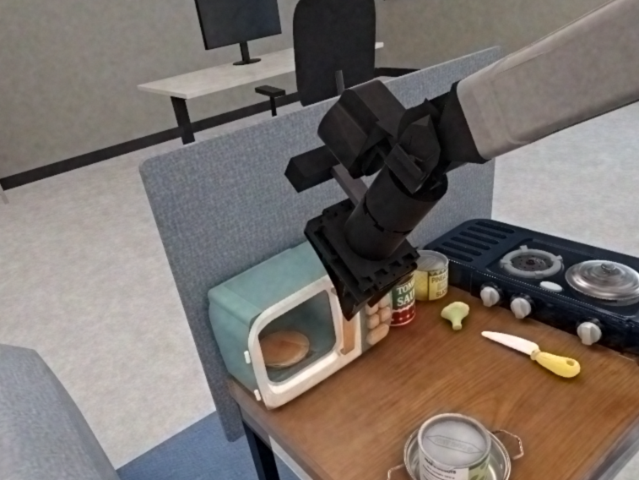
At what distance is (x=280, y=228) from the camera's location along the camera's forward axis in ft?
2.175

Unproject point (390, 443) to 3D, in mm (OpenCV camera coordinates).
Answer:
(79, 225, 537)

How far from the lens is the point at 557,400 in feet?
1.857

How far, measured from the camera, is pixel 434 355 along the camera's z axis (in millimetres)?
660

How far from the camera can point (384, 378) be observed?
2.073ft

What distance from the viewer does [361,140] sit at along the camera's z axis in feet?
1.462

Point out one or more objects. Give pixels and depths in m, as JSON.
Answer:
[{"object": "dark blue toy stove", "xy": [500, 257], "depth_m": 0.787}, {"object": "silver pot lid", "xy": [604, 286], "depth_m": 0.650}, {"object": "yellow handled toy knife", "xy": [569, 364], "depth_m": 0.599}]

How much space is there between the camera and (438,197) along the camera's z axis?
1.426 feet

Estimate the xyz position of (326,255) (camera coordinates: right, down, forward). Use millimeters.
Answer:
(7, 18, 521)

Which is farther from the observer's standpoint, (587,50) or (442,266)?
(442,266)

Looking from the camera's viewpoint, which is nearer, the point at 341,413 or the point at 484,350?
the point at 341,413

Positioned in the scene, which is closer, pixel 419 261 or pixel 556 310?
pixel 556 310

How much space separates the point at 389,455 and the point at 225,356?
0.239 metres

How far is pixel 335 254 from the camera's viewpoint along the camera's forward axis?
0.522 metres

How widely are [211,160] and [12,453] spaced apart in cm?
35.5

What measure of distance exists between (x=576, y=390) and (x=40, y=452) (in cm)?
58.3

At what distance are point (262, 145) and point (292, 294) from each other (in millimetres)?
180

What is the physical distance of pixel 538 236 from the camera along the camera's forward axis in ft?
2.722
